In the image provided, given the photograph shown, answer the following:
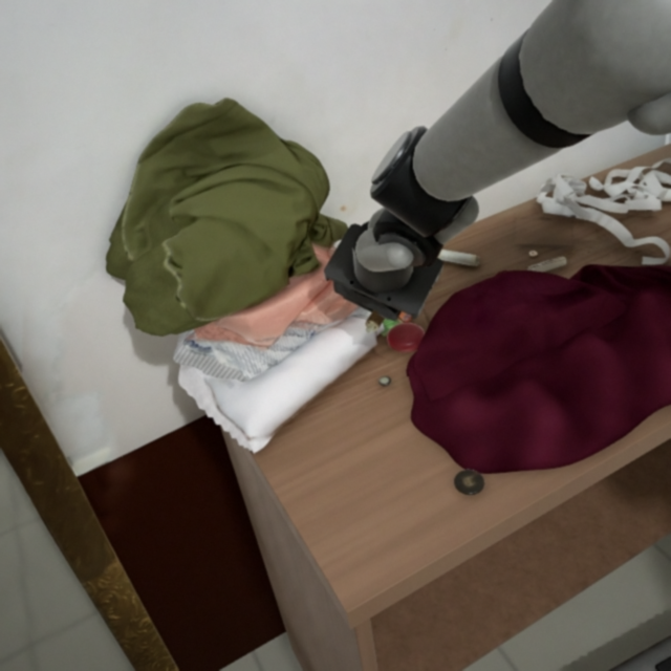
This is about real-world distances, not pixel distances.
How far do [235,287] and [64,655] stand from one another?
2.332 feet

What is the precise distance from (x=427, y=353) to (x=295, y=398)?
0.163m

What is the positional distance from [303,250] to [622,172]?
620mm

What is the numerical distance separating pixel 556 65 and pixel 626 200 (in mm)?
781

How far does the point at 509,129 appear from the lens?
0.360 meters

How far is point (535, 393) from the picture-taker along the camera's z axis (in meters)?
0.695

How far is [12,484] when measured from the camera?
2.812 feet

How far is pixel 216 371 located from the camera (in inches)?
29.60

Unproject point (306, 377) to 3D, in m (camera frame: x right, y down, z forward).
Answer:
(-0.032, 0.048, 0.758)

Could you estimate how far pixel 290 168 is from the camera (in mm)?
741

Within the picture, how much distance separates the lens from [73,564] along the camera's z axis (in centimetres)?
95.2

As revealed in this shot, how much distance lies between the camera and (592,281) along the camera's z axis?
0.847m

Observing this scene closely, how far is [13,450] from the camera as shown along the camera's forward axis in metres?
0.826

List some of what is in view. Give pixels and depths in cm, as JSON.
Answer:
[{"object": "olive green garment", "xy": [217, 194], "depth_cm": 73.0}, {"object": "dark button", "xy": [463, 478], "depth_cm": 67.4}, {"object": "maroon fabric", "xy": [533, 382], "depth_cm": 71.6}, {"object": "red round lid", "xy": [403, 338], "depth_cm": 82.7}, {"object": "striped folded cloth", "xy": [251, 361], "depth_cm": 73.7}, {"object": "tangled white elastic band", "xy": [649, 189], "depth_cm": 102.8}]

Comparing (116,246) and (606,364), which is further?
(116,246)

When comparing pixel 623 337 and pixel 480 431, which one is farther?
pixel 623 337

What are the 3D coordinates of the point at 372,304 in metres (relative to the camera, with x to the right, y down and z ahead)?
(0.037, -0.030, 0.664)

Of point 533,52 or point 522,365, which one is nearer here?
point 533,52
